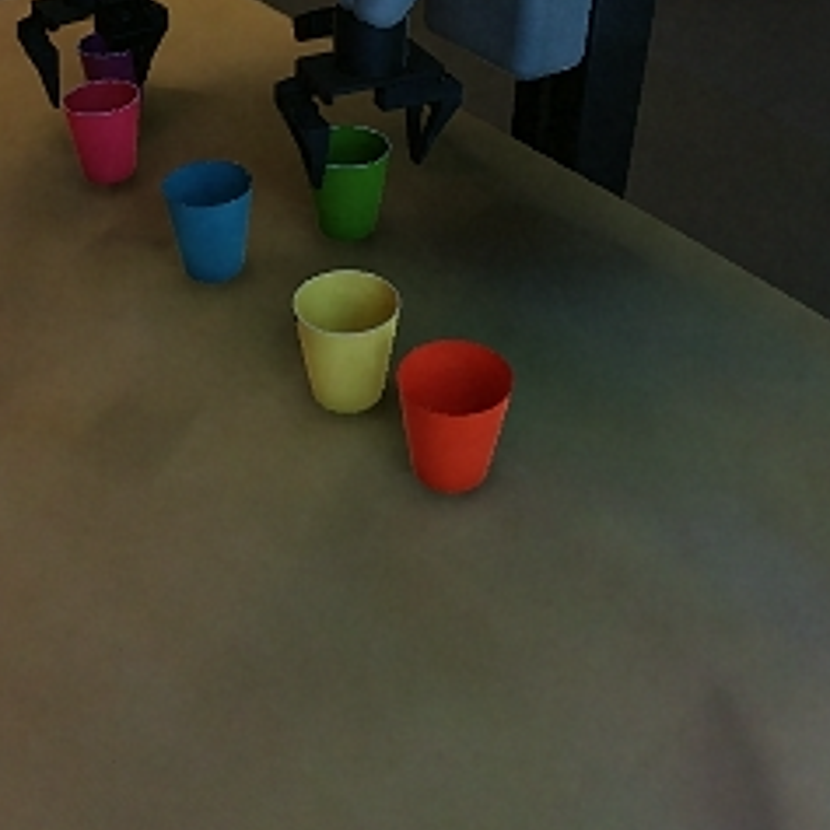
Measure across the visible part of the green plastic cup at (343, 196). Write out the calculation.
Actual span: about 10.7 cm
Edges: (335, 237), (358, 126)
Apparent span = sqrt((358 - 335)^2 + (237 - 126)^2) = 113 px
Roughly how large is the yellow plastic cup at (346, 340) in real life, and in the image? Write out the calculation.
Actual span: about 10.6 cm
Edges: (346, 270), (346, 412)
Apparent span = 412 - 270 = 142 px
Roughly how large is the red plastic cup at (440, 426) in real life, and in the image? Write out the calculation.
Actual span: about 10.2 cm
Edges: (425, 482), (465, 342)
Apparent span = sqrt((465 - 425)^2 + (482 - 342)^2) = 146 px
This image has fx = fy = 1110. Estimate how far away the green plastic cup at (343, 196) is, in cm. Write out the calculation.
Depth = focal length * actual span / apparent span = 1110 * 10.7 / 113 = 105.1 cm
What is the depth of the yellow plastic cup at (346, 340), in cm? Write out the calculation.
Depth = focal length * actual span / apparent span = 1110 * 10.6 / 142 = 82.9 cm
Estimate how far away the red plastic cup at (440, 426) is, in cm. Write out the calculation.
Depth = focal length * actual span / apparent span = 1110 * 10.2 / 146 = 77.5 cm
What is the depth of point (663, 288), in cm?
100.0
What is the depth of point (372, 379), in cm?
81.0
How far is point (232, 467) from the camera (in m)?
0.77
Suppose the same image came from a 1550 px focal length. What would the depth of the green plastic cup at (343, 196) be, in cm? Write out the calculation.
Depth = focal length * actual span / apparent span = 1550 * 10.7 / 113 = 146.8 cm
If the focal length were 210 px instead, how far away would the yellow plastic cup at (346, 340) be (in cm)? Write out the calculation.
Depth = focal length * actual span / apparent span = 210 * 10.6 / 142 = 15.7 cm
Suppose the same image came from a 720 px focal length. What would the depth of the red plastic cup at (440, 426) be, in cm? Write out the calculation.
Depth = focal length * actual span / apparent span = 720 * 10.2 / 146 = 50.3 cm
